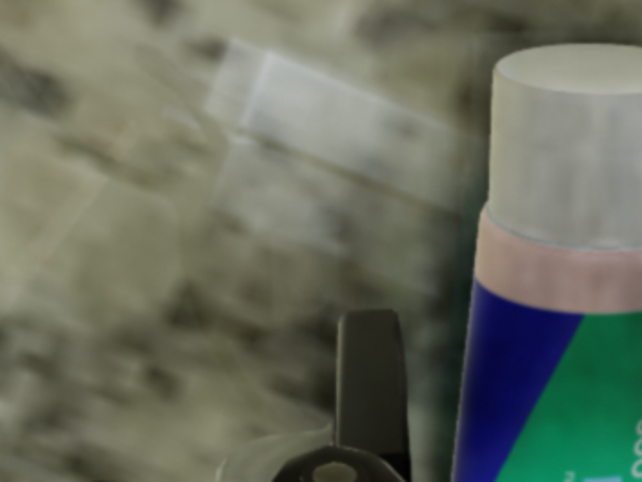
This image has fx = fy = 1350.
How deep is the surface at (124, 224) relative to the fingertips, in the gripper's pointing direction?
about 0.007 m
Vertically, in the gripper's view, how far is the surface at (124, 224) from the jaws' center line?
up 0.016 m
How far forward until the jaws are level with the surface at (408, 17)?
about 0.009 m
